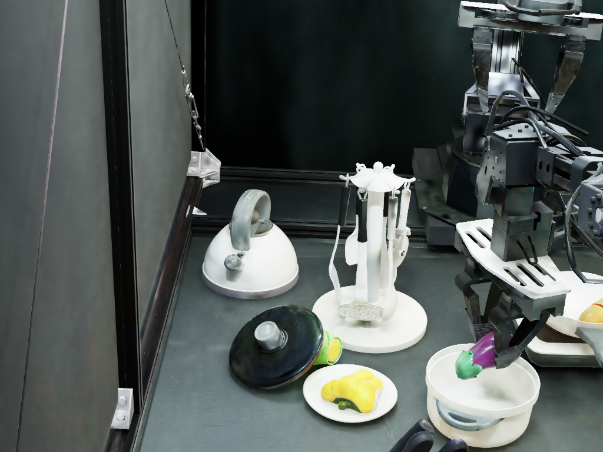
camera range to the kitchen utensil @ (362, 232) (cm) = 111
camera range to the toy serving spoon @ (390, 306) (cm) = 114
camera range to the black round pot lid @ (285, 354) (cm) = 109
